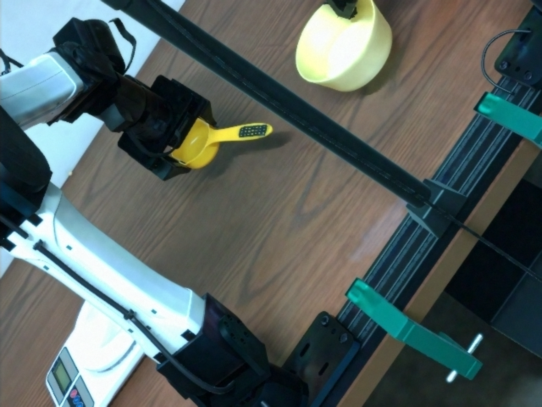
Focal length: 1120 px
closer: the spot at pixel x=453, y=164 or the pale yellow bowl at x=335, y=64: spot at pixel x=453, y=164
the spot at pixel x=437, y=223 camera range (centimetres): 110
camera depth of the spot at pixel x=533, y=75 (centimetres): 110
